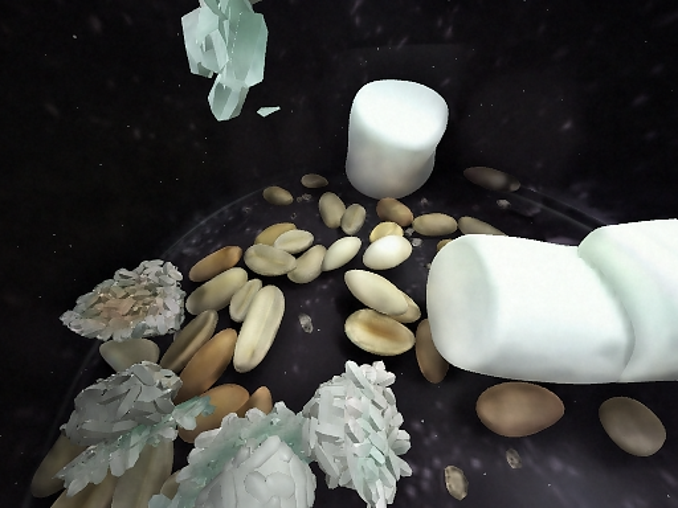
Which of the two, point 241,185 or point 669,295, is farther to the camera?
point 241,185

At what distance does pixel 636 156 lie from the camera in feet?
0.222

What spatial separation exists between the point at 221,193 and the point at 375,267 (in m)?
0.063

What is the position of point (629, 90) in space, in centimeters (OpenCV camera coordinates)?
(7.4, -4.2, 6.3)

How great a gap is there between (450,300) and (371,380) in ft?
0.072

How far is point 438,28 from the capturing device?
2.93 inches

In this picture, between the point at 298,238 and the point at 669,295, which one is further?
the point at 298,238

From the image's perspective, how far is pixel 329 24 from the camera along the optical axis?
0.074 meters

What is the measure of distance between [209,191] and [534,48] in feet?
0.354

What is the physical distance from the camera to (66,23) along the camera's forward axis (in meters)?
0.049

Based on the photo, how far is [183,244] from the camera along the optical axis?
3.26 inches

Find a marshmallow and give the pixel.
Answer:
[379,148]

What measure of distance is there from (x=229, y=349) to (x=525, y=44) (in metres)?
0.113

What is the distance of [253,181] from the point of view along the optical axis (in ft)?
0.319

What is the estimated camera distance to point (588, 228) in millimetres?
80

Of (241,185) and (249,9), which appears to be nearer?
(249,9)

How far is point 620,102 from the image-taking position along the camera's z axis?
65 millimetres

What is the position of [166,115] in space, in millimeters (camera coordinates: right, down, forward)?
(-48, -38, 69)
